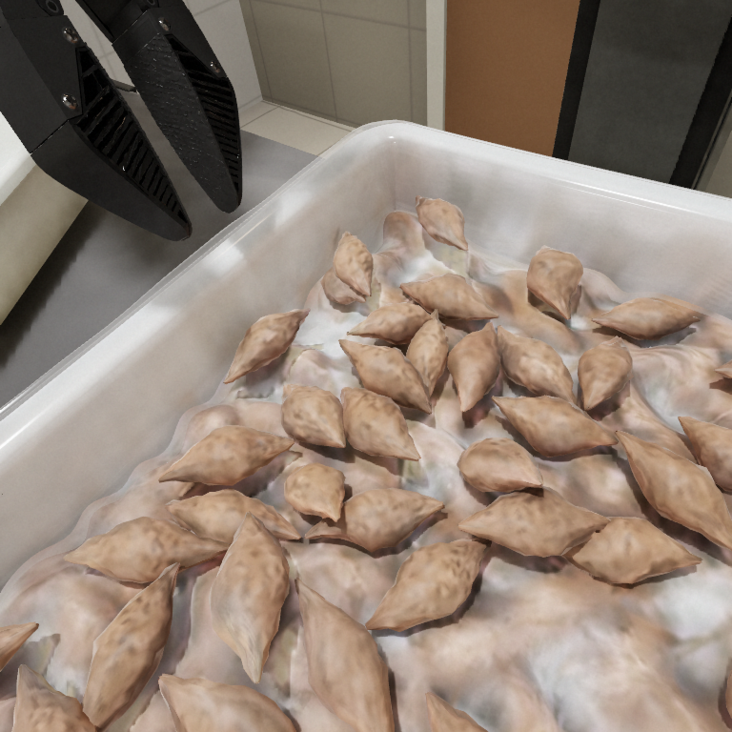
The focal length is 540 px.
- Say whether the surface at [490, 607] is located less than 15 centimeters from the camera that shot this.
a: Yes
b: No
- b
- The surface at [652, 3] or the surface at [267, 484], which one's closer?
a: the surface at [267, 484]
b: the surface at [652, 3]
- a
- What's the camera depth reading for the surface at [549, 1]?
a: 258.3 centimeters
b: 152.9 centimeters
- b
- In three-dimensional space, how far apart are the surface at [652, 3] and the surface at [186, 460]?
a: 50.6 centimeters
b: 20.0 centimeters
c: 12.6 centimeters
d: 31.8 centimeters
- a
- Range to the surface at [186, 460]?
a: 76.9 centimeters
b: 41.2 centimeters
c: 22.0 centimeters
- c
- How much larger is the depth of the surface at [393, 265] than that of the surface at [109, 568]?
a: 11.5 centimeters
b: 21.5 centimeters
- a
- The surface at [393, 265] and the surface at [267, 484]: distance?
a: 14.8 centimeters
b: 23.9 centimeters
c: 9.1 centimeters
d: 38.8 centimeters
- a
